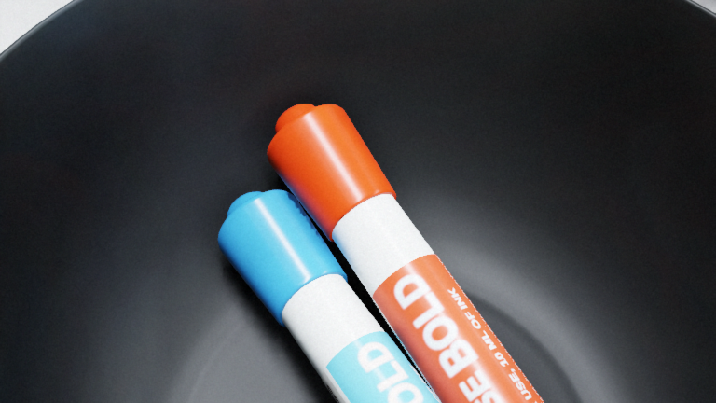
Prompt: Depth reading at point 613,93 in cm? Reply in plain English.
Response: 21.7 centimeters from the camera.

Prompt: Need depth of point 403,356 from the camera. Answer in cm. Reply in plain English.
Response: 19.9 centimeters.

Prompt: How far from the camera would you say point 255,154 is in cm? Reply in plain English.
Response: I'd estimate 22.8 centimeters.

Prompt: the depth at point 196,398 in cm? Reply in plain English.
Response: Depth: 21.2 centimeters.

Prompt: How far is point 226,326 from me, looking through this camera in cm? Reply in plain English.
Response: That's 22.2 centimeters.

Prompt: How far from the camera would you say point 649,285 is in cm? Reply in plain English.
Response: I'd say 22.2 centimeters.

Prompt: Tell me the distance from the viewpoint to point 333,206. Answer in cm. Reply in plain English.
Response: That's 20.8 centimeters.

